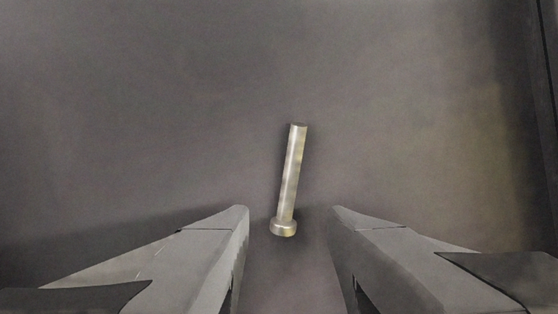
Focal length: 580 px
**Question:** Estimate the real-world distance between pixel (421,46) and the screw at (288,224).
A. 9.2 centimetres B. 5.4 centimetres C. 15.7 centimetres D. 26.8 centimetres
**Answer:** B.

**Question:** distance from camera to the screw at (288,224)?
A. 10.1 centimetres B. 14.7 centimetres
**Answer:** B.

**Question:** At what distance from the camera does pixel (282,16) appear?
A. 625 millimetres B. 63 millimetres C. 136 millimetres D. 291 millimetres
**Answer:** C.

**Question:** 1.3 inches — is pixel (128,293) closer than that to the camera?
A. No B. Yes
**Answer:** A.

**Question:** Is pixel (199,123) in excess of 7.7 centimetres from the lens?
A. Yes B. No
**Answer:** A.

